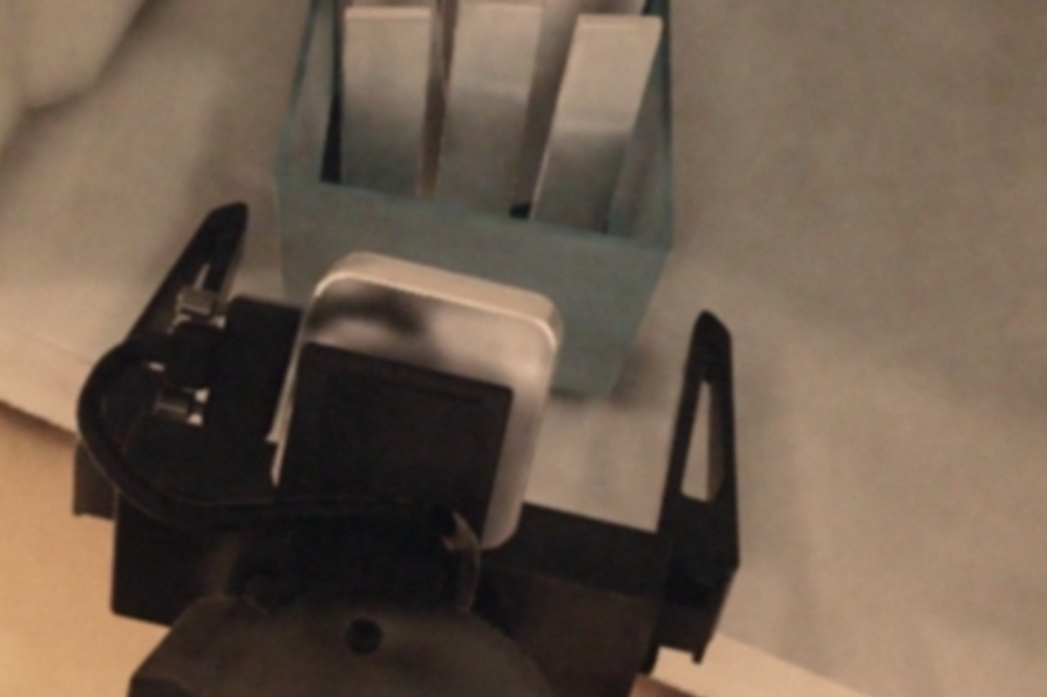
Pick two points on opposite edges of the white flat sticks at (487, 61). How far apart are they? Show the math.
Physical size: about 6.4 cm
Opposite edges: (339, 34), (642, 90)
Size in pixels = sqrt((642 - 339)^2 + (90 - 34)^2) = 308 px
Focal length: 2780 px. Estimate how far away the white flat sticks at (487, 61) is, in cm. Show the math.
Depth = focal length * physical size / size in pixels = 2780 * 6.4 / 308 = 57.8 cm
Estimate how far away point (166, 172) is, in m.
0.65
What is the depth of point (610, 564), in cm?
52.9
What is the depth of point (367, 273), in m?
0.47
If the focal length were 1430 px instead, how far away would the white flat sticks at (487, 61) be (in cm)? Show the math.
Depth = focal length * physical size / size in pixels = 1430 * 6.4 / 308 = 29.7 cm
